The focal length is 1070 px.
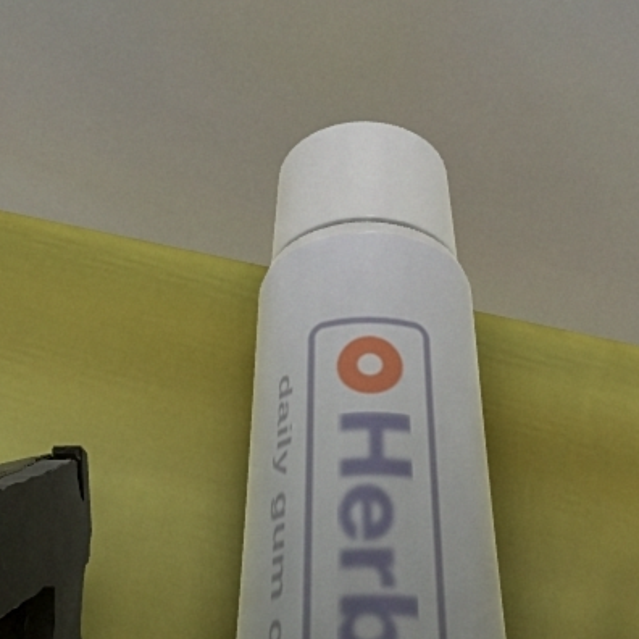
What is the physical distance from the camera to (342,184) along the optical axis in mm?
139

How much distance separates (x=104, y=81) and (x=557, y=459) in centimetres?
19.3

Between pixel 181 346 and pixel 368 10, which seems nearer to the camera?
pixel 181 346

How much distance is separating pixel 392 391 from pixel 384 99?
14.4cm

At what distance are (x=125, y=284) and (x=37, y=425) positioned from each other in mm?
26

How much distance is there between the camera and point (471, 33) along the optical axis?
22.9 centimetres

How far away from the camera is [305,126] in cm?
26.6

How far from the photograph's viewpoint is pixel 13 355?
15.7cm

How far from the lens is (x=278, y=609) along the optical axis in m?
0.11

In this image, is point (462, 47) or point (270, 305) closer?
point (270, 305)

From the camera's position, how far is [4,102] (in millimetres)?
323

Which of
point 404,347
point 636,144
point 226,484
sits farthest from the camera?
point 636,144

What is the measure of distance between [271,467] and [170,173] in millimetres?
199

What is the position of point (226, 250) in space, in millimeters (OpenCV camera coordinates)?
(-27, -20, 316)

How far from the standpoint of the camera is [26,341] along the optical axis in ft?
0.52

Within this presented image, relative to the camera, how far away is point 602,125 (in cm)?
23.1

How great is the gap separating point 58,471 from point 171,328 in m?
0.07

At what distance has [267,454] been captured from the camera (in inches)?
4.77

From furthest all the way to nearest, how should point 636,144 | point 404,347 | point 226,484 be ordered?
1. point 636,144
2. point 226,484
3. point 404,347

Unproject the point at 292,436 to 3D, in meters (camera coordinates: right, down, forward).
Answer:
(-0.003, 0.013, 0.119)

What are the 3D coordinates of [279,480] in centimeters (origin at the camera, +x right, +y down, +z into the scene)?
(-0.4, 1.7, 11.7)

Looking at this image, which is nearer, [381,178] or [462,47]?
[381,178]

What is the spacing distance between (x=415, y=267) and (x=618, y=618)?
1.93 inches
